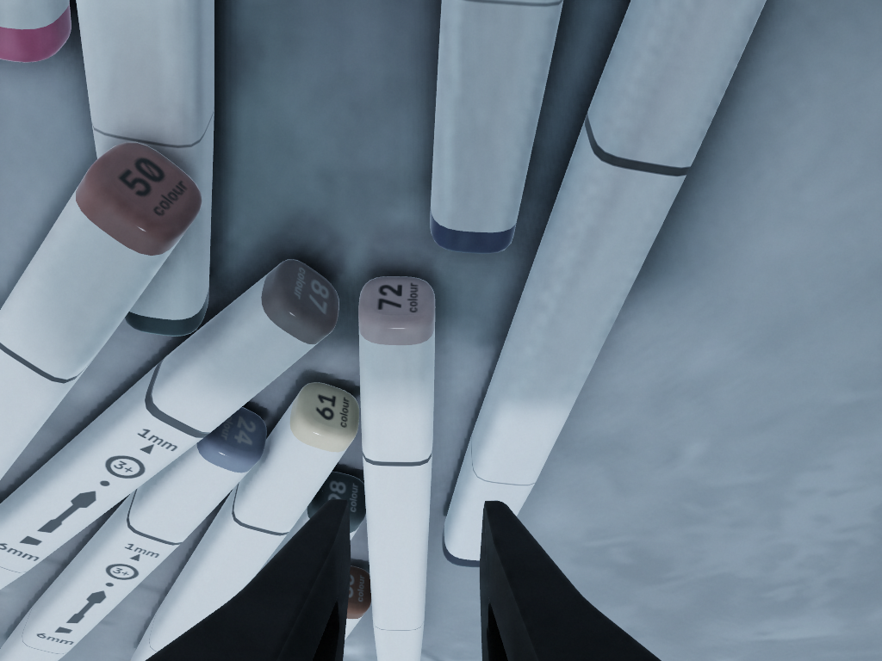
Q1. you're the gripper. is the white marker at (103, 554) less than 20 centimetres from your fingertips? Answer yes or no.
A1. Yes.

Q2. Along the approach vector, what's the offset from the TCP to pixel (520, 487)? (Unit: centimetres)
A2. 3.5 centimetres.

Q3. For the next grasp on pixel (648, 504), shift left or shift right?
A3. Right.

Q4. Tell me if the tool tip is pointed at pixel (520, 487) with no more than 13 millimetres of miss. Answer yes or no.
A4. No.

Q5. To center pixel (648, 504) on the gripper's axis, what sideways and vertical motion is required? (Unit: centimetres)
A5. 5.6 centimetres to the right and 4.3 centimetres down.

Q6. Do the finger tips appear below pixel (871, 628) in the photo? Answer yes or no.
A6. No.

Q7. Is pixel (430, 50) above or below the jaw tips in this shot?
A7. Above.

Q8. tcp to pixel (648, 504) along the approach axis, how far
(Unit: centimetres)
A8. 5.8 centimetres.

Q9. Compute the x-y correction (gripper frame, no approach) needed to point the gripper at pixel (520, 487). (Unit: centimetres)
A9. 2.1 centimetres to the right and 1.9 centimetres down.

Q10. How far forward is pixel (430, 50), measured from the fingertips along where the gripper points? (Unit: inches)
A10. 0.9 inches.

